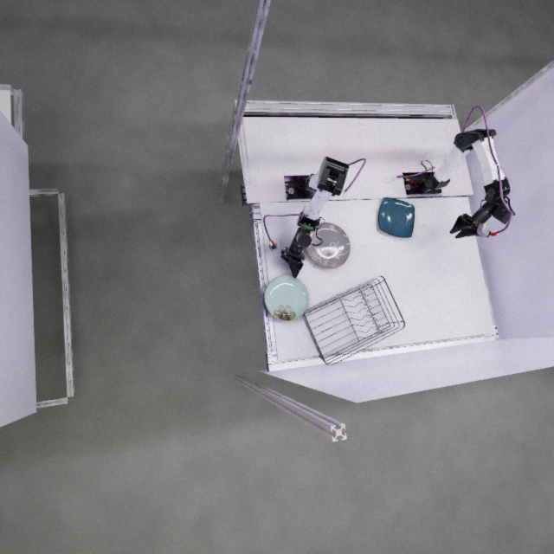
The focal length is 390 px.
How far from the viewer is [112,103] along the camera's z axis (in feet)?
8.039

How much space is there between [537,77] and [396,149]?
0.624m

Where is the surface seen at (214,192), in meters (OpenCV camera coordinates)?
(-0.406, -0.546, 2.496)

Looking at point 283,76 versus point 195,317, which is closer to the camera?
point 195,317

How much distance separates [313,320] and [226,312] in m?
0.848

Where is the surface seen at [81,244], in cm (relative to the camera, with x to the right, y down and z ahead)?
(-114.2, -19.0, 225.6)

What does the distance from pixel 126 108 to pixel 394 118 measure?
5.426 ft

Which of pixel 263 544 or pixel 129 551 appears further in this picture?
pixel 263 544

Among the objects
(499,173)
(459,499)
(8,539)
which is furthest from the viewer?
(459,499)

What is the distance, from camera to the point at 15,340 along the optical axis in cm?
133.1

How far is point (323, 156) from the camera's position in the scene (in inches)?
72.99

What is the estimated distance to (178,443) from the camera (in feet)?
7.154

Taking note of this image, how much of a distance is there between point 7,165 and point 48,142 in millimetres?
1077

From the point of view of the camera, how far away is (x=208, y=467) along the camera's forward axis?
2.193m

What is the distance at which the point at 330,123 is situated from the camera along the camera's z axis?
1.896m

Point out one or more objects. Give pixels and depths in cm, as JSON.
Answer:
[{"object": "light blue round plate", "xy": [285, 292], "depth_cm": 168.2}, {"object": "dark square plate", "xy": [389, 213], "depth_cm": 187.1}]

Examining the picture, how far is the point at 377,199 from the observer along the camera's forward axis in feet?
6.248

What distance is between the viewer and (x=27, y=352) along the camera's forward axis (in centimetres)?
142.3
